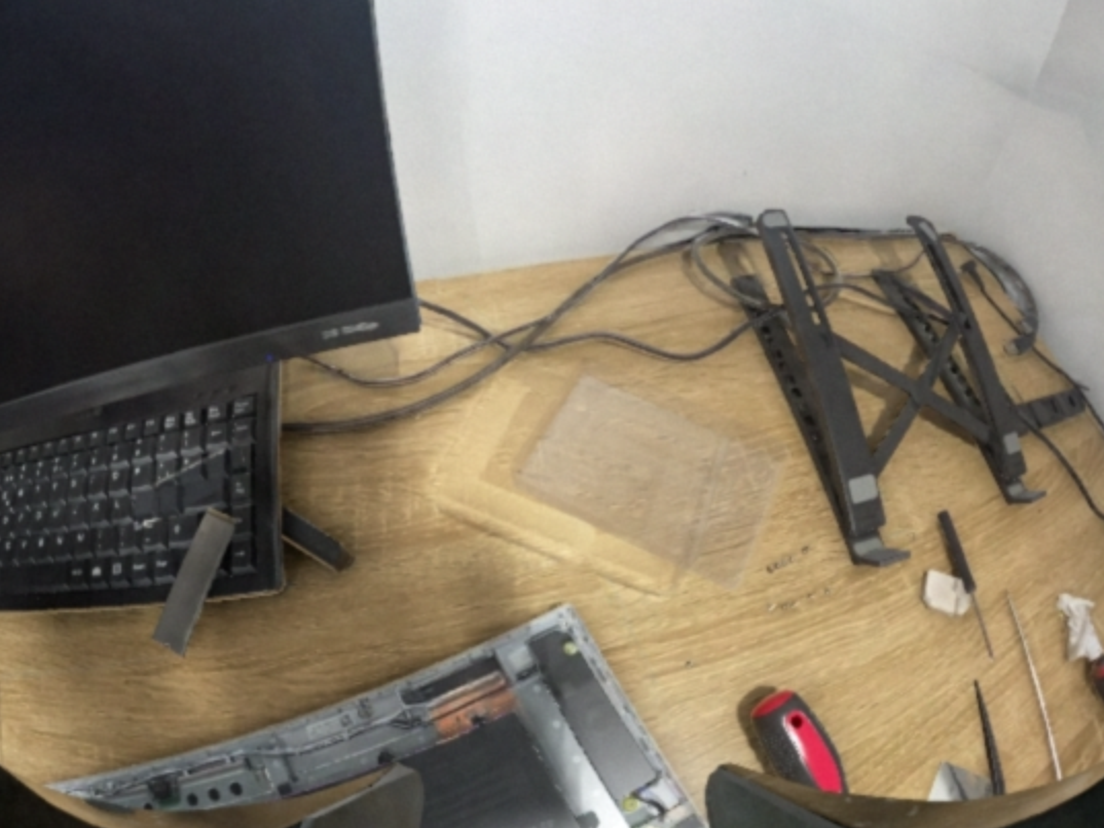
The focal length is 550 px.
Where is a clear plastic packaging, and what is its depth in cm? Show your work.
Location: (626, 446)
Endpoints: (538, 419), (770, 521)
Apparent size = sqrt((770 - 538)^2 + (521 - 419)^2) = 253 px
Physical size ≈ 14.6 cm
Distance from the camera = focal length * physical size / apparent size = 550 * 14.6 / 253 = 31.7 cm
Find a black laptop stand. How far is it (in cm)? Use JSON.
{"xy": [831, 409], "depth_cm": 29.2}
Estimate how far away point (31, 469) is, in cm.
24.7
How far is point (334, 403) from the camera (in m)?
0.328
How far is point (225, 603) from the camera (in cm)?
24.7
